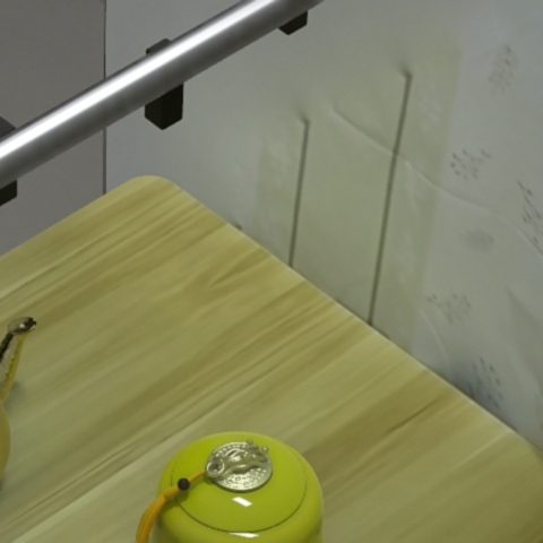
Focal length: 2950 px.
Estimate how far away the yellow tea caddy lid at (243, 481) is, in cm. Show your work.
Real size ≈ 10.6 cm
Endpoints: (166, 489), (305, 476)
Size in the image = √((305 - 166)² + (489 - 476)²) = 140 px
Distance = focal length × real size / size in the image = 2950 × 10.6 / 140 = 223.4 cm
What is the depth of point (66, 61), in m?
3.828
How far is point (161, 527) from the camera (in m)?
2.189
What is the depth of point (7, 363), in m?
2.309
